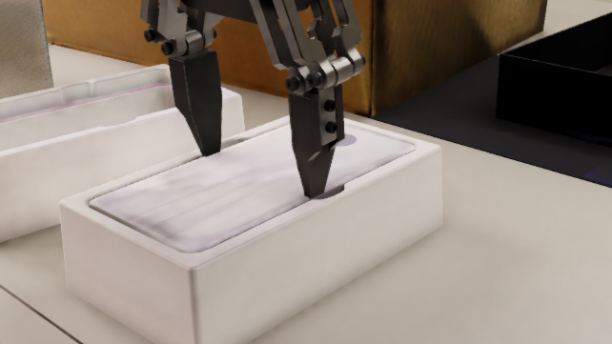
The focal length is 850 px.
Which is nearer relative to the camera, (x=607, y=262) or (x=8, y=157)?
(x=607, y=262)

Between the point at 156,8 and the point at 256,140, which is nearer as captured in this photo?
the point at 156,8

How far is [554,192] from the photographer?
1.617 feet

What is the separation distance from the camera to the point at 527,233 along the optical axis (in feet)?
1.464

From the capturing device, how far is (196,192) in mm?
394

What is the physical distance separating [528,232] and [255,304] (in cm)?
16.6

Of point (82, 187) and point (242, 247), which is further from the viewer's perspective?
point (82, 187)

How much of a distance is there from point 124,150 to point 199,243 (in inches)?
6.07

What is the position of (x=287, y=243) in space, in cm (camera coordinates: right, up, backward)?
(-0.8, -3.1, -36.7)

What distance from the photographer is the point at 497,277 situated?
1.332 ft

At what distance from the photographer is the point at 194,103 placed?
41.8 centimetres

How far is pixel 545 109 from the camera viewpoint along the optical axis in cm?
57.6

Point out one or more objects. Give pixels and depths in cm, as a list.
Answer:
- white box (272, 283): 36.6 cm
- black box (551, 82): 56.7 cm

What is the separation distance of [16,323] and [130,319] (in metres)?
0.053

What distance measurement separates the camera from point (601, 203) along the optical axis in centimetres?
47.7

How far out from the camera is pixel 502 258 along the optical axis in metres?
0.423

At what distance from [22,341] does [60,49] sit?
1.631 ft

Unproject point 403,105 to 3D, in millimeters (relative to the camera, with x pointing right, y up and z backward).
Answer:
(73, 50, -638)
